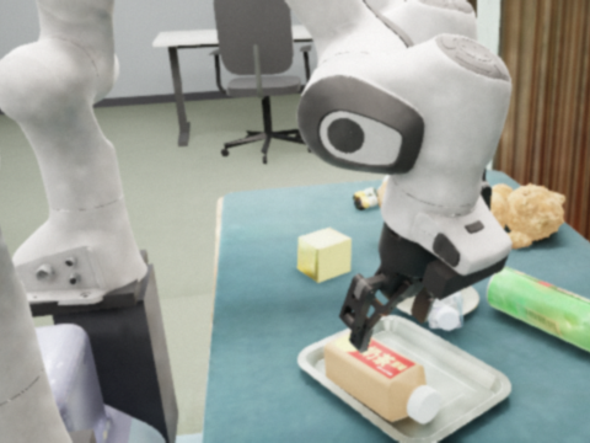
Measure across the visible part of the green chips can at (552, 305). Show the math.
True size ≈ 6.2 cm
Opposite edges: (543, 330), (560, 288)
Size in pixels = √((560 − 543)² + (330 − 288)²) = 45 px
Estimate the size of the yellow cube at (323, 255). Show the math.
True size ≈ 9.2 cm
Opposite edges: (297, 255), (350, 255)
Size in pixels = 350 − 297 = 53 px
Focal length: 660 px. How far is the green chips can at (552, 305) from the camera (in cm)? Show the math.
Distance from the camera = focal length × true size ÷ size in pixels = 660 × 6.2 ÷ 45 = 90.9 cm
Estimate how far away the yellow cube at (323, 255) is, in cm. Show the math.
Distance from the camera = focal length × true size ÷ size in pixels = 660 × 9.2 ÷ 53 = 114.6 cm
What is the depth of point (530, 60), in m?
1.467
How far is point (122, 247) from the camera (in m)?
1.052
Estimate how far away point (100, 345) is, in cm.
106.9
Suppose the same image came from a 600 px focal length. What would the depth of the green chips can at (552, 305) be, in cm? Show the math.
Distance from the camera = focal length × true size ÷ size in pixels = 600 × 6.2 ÷ 45 = 82.7 cm
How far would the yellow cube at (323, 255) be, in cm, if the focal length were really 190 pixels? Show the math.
Distance from the camera = focal length × true size ÷ size in pixels = 190 × 9.2 ÷ 53 = 33.0 cm
